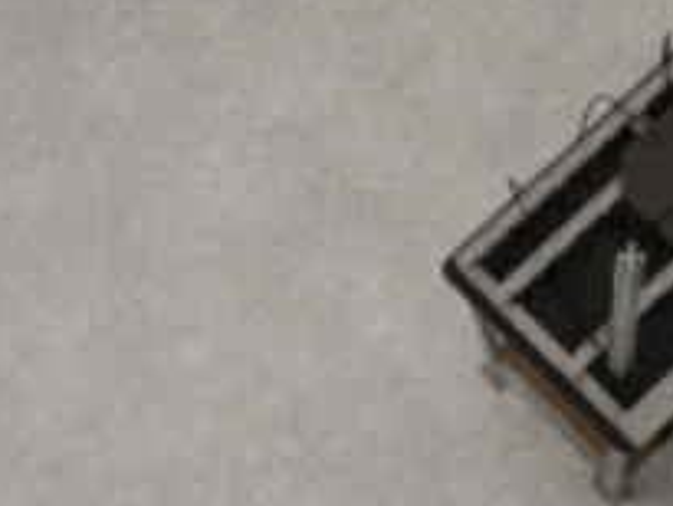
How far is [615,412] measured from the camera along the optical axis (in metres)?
1.490

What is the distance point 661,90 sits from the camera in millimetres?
1609

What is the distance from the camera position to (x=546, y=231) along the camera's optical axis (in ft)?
5.255

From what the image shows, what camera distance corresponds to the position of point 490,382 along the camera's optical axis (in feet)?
6.990

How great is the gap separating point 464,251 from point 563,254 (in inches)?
5.22

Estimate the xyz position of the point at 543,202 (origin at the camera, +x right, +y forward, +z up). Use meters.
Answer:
(0.279, 1.616, 0.068)

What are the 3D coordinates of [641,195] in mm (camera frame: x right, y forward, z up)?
(390, 1527, 74)

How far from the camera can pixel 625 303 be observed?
1224 millimetres

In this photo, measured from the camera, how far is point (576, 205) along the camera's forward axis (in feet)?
5.268

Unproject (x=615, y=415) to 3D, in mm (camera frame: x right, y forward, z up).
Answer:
(351, 1488, -202)

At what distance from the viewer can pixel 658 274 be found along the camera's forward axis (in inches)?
61.10

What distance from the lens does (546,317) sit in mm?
1563

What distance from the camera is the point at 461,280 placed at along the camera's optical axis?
1.603 meters
